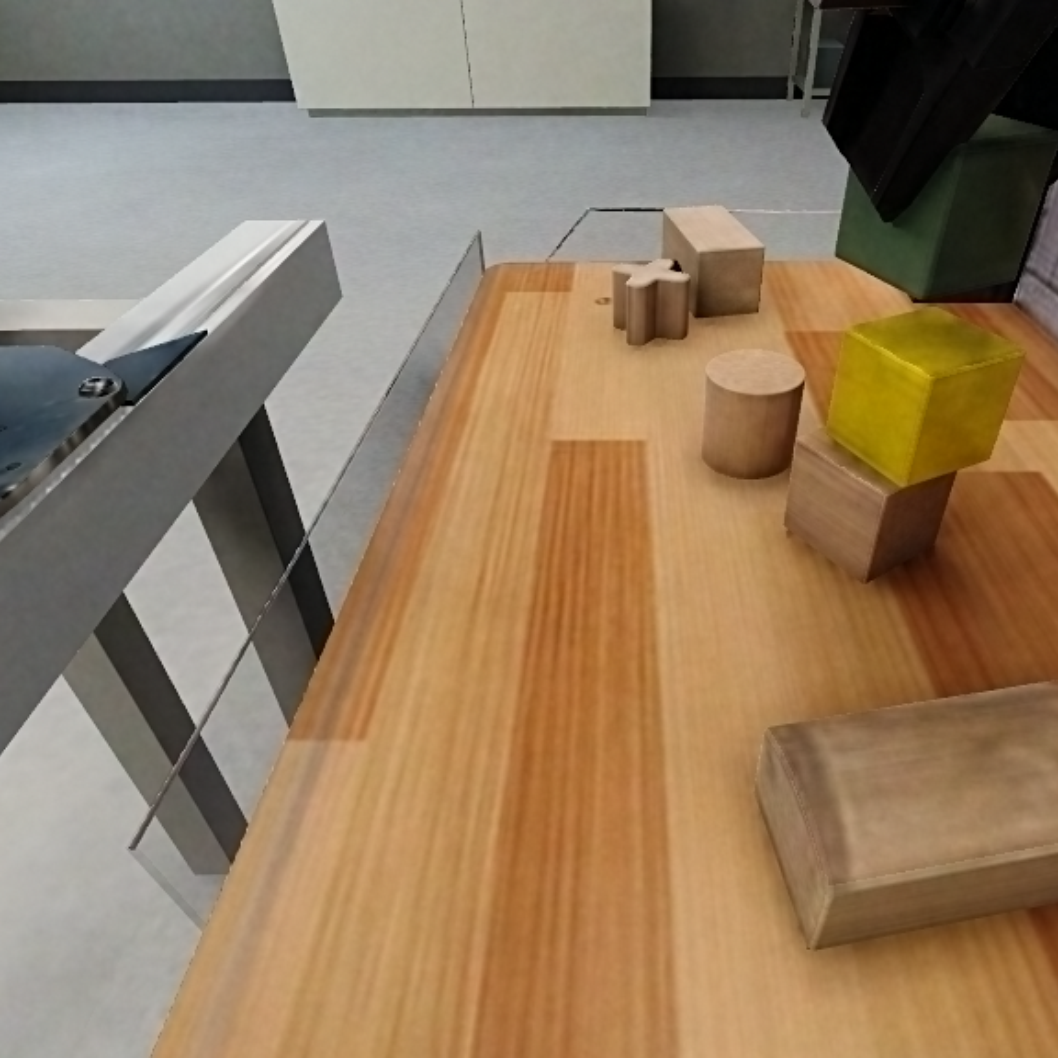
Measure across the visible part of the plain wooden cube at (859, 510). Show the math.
Physical size ≈ 4.0 cm
Opposite edges: (788, 486), (936, 536)
Size in the image = √((936 - 788)² + (536 - 486)²) = 156 px
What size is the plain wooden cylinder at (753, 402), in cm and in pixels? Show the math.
Physical size ≈ 3.9 cm
Opposite edges: (748, 479), (757, 349)
Size in the image = √((757 - 748)² + (479 - 349)²) = 130 px
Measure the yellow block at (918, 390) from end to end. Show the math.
Physical size ≈ 4.2 cm
Opposite edges: (888, 479), (945, 311)
Size in the image = √((945 - 888)² + (479 - 311)²) = 177 px
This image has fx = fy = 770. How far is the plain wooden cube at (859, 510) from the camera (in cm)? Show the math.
Depth = focal length · physical size / size in the image = 770 · 4.0 / 156 = 19.7 cm
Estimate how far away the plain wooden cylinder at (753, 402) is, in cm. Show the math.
Depth = focal length · physical size / size in the image = 770 · 3.9 / 130 = 23.1 cm
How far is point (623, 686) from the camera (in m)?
0.166
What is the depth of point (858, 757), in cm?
12.4
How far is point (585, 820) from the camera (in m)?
0.141
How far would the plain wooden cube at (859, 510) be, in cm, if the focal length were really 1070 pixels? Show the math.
Depth = focal length · physical size / size in the image = 1070 · 4.0 / 156 = 27.4 cm
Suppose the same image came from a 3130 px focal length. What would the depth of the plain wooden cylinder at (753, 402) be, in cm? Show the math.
Depth = focal length · physical size / size in the image = 3130 · 3.9 / 130 = 93.9 cm
